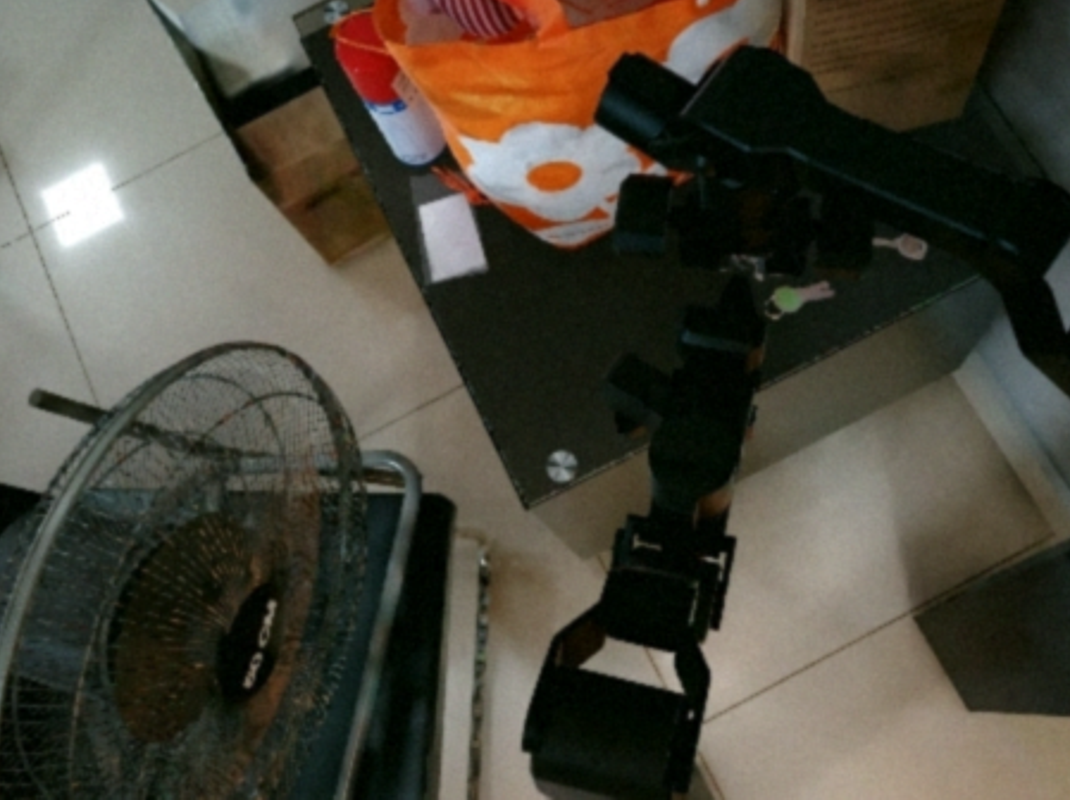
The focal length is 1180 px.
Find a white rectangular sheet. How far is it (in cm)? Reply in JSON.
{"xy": [458, 241], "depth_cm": 122.4}
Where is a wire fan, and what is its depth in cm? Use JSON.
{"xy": [201, 489], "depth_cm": 98.1}
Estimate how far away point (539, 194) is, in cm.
109.2
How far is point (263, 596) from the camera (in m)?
0.975
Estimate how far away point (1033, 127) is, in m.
1.170
